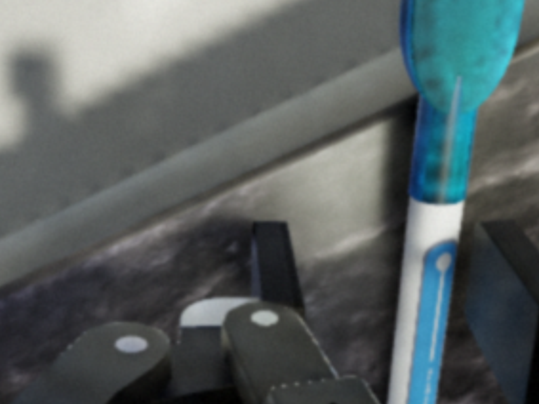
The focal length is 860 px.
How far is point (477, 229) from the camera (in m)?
0.161
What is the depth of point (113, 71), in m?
0.342
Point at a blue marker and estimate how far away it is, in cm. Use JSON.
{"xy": [452, 132], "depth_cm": 15.2}
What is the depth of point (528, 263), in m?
0.143
